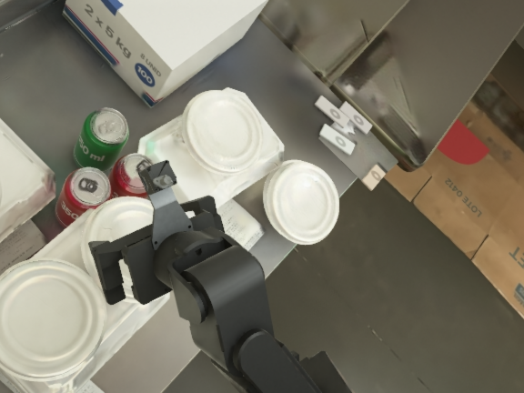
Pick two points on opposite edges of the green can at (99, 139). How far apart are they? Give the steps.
Actual size ≈ 6.6 cm
Endpoints: (80, 132), (122, 148)
Apparent size = √((122 − 80)² + (148 − 132)²) = 45 px
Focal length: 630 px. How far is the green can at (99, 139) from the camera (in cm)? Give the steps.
Distance = focal length × actual size / apparent size = 630 × 6.6 / 45 = 92.4 cm
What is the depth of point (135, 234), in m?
0.636
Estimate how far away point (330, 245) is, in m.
2.076
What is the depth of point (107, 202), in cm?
79.6
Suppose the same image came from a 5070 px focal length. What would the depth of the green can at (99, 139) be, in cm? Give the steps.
Distance = focal length × actual size / apparent size = 5070 × 6.6 / 45 = 743.6 cm
